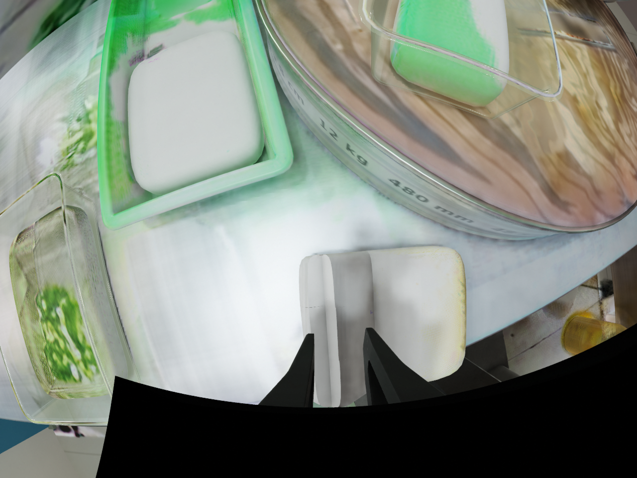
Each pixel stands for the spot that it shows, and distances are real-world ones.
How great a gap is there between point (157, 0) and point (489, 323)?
1.765 feet

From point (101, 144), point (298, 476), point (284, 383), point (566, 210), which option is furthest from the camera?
point (101, 144)

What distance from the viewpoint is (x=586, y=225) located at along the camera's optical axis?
162mm

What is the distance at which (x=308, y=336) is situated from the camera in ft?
0.41

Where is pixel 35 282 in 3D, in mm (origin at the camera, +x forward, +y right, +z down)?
(210, -291, 45)

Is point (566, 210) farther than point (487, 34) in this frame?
Yes

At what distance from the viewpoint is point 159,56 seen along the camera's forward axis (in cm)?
22.2

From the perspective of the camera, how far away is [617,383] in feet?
0.06

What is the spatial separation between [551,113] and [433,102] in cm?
10.6

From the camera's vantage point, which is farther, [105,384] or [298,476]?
[105,384]

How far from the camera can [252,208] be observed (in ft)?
0.81

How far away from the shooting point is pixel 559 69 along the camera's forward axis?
109 mm

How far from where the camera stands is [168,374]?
9.42 inches

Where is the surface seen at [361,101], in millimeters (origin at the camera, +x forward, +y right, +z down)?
(168, 26, -83)

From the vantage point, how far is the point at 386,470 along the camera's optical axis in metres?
0.02

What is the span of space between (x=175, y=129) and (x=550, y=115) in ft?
0.97

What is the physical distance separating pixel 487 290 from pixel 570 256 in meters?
0.12
